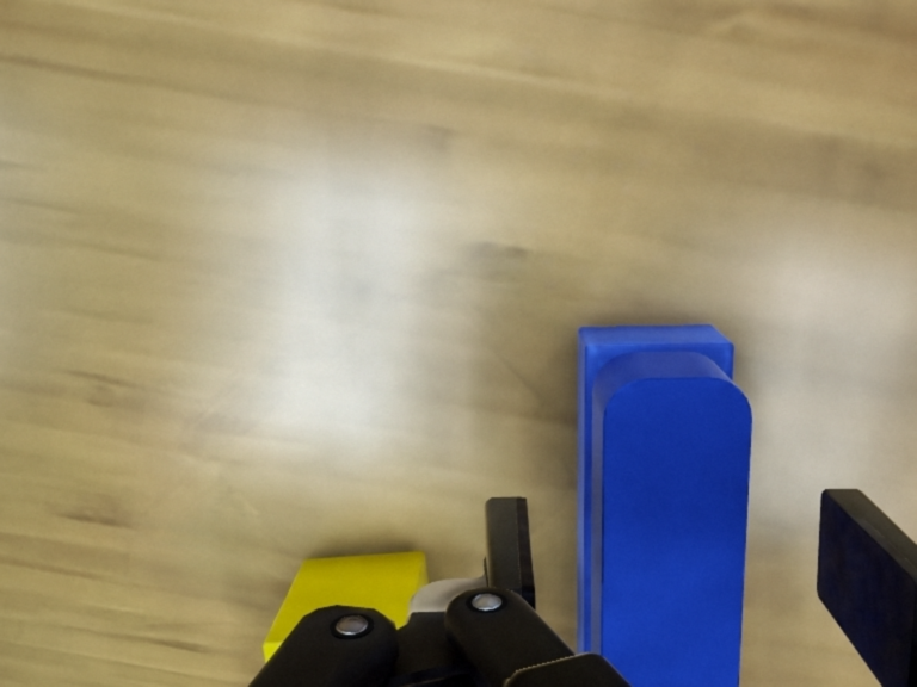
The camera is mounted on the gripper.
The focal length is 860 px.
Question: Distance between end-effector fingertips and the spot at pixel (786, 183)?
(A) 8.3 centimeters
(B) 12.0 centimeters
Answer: (A) 8.3 centimeters

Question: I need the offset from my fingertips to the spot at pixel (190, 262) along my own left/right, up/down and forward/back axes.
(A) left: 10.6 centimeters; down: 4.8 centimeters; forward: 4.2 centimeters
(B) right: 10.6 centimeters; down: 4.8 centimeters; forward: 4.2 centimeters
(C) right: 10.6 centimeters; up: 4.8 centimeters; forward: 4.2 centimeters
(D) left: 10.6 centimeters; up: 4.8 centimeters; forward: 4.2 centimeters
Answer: (D) left: 10.6 centimeters; up: 4.8 centimeters; forward: 4.2 centimeters

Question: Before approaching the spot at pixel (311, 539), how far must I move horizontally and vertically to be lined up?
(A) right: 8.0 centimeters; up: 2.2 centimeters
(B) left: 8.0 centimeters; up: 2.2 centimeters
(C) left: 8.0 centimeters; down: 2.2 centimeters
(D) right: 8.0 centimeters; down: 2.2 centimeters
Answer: (C) left: 8.0 centimeters; down: 2.2 centimeters

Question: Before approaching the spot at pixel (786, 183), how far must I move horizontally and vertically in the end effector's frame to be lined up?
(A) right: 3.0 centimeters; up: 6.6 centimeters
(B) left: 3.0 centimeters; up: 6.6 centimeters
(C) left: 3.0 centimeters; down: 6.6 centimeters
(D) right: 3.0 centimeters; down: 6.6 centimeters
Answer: (A) right: 3.0 centimeters; up: 6.6 centimeters

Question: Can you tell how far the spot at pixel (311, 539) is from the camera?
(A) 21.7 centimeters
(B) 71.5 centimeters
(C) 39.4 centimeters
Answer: (A) 21.7 centimeters

